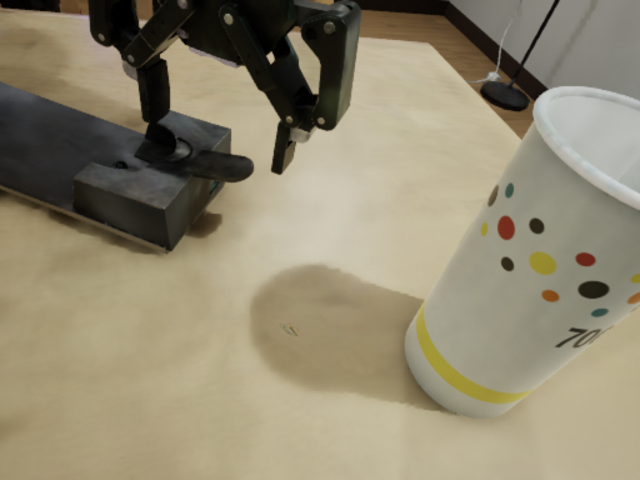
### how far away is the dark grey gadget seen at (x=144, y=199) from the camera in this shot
approx. 27.2 centimetres

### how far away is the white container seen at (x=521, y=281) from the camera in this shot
approx. 19.1 centimetres

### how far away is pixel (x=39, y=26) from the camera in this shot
approx. 49.2 centimetres

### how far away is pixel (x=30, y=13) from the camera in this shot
approx. 51.0 centimetres

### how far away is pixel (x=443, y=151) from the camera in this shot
approx. 47.4 centimetres

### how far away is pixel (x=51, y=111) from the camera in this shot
approx. 36.7 centimetres

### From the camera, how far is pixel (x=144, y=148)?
approx. 35.5 centimetres

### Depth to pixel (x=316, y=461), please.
approx. 23.4 centimetres

